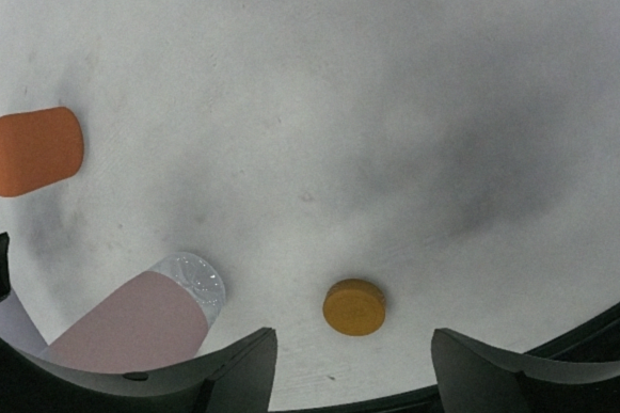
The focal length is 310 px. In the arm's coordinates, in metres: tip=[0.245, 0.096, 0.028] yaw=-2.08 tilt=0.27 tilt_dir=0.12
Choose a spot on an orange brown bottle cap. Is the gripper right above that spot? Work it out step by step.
Orange brown bottle cap: at (358, 317)
Going straight down, the gripper lands at: (371, 248)
Error right in the image ≈ -0.005 m
Error up in the image ≈ -0.044 m
Image right, in the arm's axes = (cos(yaw), sin(yaw)) = (cos(-2.08), sin(-2.08)) = (-0.487, -0.873)
Image up, in the arm's axes = (-sin(yaw), cos(yaw)) = (0.873, -0.487)
Move = error right × image right + error up × image up = -0.005 × (-0.487, -0.873) + (-0.044) × (0.873, -0.487) = (-0.036, 0.026) m
Target = tip + move = (0.245, 0.096) + (-0.036, 0.026) = (0.209, 0.122) m
Distance to move = √((-0.036)² + 0.026²) = 0.044 m
Lined up (within 0.02 m)? 0.044 ≥ 0.02, so no
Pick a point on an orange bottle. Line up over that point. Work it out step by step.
Orange bottle: at (9, 159)
Going straight down, the gripper lands at: (371, 248)
Error right in the image ≈ -0.234 m
Error up in the image ≈ 0.065 m
Image right, in the arm's axes = (cos(yaw), sin(yaw)) = (cos(-2.08), sin(-2.08)) = (-0.487, -0.873)
Image up, in the arm's axes = (-sin(yaw), cos(yaw)) = (0.873, -0.487)
Move = error right × image right + error up × image up = -0.234 × (-0.487, -0.873) + 0.065 × (0.873, -0.487) = (0.171, 0.173) m
Target = tip + move = (0.245, 0.096) + (0.171, 0.173) = (0.416, 0.269) m
Distance to move = √(0.171² + 0.173²) = 0.243 m
Already lined up (within 0.02 m)? 0.243 ≥ 0.02, so no
